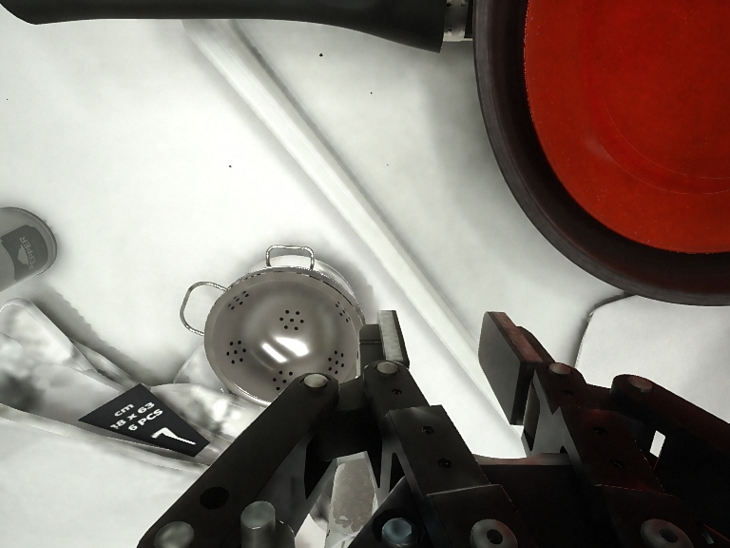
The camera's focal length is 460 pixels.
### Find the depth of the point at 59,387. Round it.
31 cm

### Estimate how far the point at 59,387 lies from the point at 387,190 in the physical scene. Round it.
25 cm

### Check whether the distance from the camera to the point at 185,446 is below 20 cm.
nope

